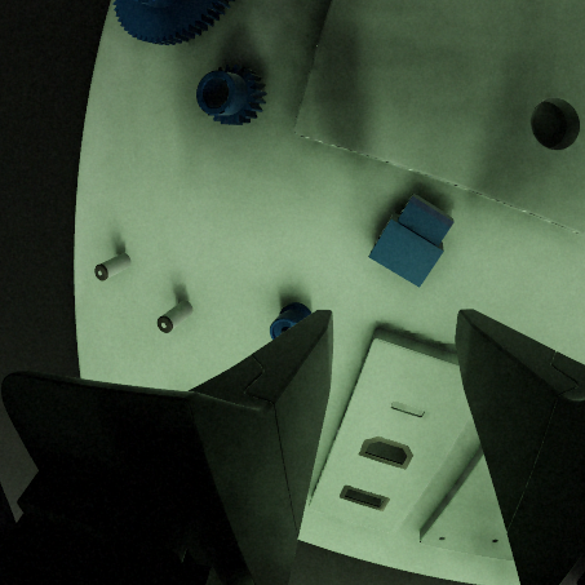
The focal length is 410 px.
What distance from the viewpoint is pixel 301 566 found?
0.261m

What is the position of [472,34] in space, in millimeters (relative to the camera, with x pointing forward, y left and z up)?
(99, -53, 80)

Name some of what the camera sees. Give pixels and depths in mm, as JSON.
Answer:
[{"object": "small blue gear", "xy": [231, 106], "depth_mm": 128}, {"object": "small blue block", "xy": [422, 226], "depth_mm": 130}]

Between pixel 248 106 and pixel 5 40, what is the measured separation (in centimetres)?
19.7

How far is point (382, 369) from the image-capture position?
15.8cm

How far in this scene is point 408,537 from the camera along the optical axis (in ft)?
0.674

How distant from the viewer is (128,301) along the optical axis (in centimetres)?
20.0

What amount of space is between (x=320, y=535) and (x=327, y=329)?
0.196 metres

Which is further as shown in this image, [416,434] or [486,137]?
[416,434]

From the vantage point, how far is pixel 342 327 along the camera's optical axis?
0.166 m

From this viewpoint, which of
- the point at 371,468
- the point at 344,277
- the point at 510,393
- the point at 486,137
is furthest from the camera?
the point at 371,468

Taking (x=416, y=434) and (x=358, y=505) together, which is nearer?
(x=416, y=434)

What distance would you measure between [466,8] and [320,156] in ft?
0.241

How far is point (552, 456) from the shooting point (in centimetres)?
5.2

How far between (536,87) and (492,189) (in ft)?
0.120

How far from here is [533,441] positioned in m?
0.058

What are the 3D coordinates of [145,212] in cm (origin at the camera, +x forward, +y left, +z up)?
(17.7, 6.8, 3.5)

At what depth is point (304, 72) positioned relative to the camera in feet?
0.439
